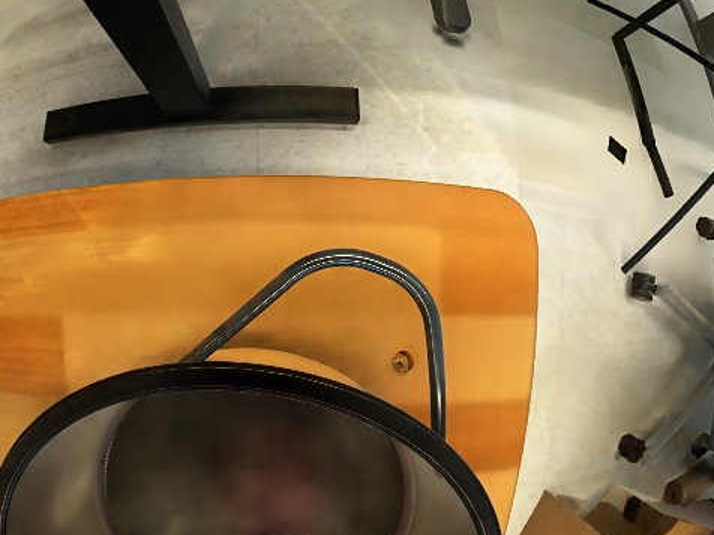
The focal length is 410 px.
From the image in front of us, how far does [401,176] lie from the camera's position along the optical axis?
0.74 meters

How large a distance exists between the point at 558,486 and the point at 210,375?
3.274ft

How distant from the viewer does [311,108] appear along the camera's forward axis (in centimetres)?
68.1

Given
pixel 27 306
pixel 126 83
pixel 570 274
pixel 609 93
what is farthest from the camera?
pixel 609 93

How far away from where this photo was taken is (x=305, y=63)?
72.1 centimetres

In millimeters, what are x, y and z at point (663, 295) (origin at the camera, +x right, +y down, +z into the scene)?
(698, 31, 745)

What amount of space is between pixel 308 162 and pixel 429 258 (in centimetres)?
61.1

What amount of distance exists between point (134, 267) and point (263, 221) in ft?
0.15

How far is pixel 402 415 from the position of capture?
0.07 metres

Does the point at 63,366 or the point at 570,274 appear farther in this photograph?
the point at 570,274

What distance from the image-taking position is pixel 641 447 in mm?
761

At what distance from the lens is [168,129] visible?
0.67 metres

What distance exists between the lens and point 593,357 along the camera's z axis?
0.80 metres

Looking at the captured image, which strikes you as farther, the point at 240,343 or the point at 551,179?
the point at 551,179

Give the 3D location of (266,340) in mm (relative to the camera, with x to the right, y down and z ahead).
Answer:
(-29, 24, 127)

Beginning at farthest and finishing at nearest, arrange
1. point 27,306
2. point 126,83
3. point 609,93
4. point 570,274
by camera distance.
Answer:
1. point 609,93
2. point 570,274
3. point 126,83
4. point 27,306

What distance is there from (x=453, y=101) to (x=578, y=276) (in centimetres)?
44.2

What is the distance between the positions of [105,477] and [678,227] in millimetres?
1262

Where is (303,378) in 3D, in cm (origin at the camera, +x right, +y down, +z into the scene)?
(-0.9, 1.9, 6.6)

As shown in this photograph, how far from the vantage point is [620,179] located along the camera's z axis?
0.84 metres

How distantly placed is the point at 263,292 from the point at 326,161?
67.4 centimetres

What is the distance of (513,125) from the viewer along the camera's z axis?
2.597 feet

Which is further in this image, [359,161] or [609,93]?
[609,93]
